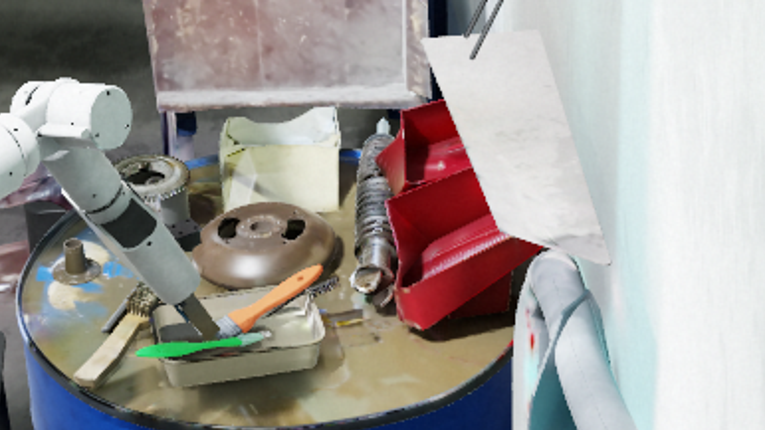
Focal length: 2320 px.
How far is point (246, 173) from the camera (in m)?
2.671
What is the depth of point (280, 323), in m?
2.442
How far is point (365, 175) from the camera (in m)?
2.625
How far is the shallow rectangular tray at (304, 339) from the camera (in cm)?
239.4
